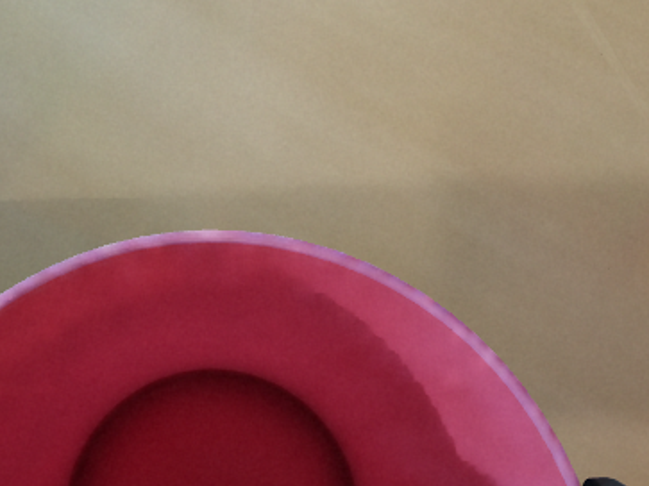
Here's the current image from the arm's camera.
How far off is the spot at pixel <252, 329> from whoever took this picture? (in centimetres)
14.5
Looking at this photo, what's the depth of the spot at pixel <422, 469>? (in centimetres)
14.4
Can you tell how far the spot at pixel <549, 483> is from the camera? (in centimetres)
10.8
